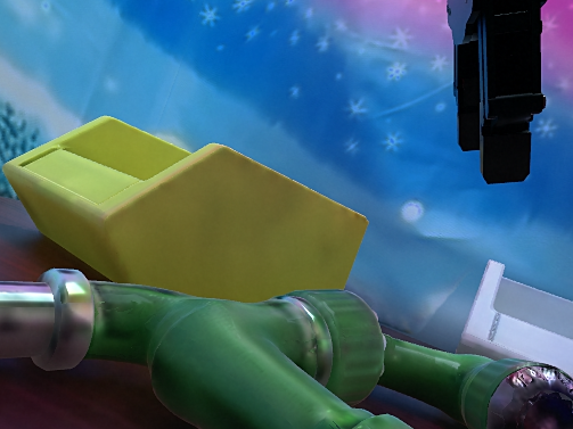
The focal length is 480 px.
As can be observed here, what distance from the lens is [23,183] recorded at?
0.262 meters

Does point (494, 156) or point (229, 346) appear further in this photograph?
point (494, 156)

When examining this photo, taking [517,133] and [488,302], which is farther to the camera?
[488,302]

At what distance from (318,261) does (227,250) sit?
0.074m

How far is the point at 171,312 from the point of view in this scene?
12.4cm

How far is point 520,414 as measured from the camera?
0.145 meters

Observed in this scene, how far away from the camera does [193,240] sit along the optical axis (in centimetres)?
23.2

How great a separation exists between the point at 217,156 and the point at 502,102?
0.414 feet

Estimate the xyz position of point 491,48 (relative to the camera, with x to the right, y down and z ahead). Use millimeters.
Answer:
(71, -58, 166)

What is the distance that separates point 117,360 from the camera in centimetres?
12.7

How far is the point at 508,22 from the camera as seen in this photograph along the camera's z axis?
16.4 centimetres

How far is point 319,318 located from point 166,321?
4.1 centimetres

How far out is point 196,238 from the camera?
0.233 meters

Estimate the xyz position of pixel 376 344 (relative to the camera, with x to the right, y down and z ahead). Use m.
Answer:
(0.027, 0.039, 0.141)

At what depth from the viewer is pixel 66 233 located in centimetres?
25.3

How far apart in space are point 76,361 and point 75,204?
114mm

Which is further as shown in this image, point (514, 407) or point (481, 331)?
point (481, 331)
